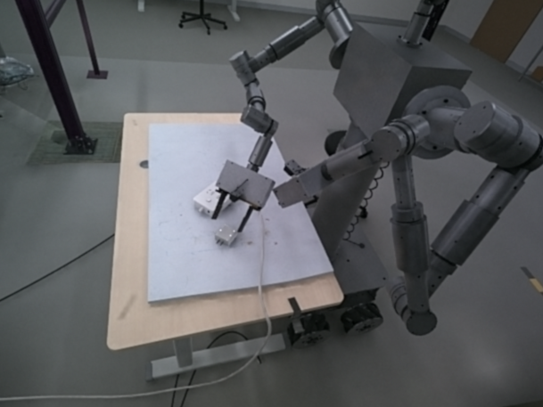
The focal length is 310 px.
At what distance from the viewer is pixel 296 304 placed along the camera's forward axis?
82.0 centimetres

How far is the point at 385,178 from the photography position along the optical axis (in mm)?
2369

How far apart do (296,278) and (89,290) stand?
1.071 m

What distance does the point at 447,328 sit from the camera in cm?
154.8

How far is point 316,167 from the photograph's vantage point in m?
0.561

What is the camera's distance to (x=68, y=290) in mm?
1398

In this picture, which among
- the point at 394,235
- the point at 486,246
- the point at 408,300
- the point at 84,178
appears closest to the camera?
the point at 394,235

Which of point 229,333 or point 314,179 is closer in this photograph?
point 314,179

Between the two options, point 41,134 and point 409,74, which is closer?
point 409,74

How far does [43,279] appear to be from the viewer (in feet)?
4.655

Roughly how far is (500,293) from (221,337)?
5.262 ft

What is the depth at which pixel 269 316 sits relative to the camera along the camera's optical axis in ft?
2.588

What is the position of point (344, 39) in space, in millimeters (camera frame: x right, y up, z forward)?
(223, 497, 929)

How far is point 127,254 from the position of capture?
85.4 cm

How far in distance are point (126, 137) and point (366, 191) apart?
93.6cm

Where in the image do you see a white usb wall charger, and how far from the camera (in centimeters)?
[226, 240], 88.2 centimeters

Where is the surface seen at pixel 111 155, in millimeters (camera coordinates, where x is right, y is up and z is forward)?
(-1049, 315, 2034)

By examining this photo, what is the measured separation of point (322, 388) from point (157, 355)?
0.694m
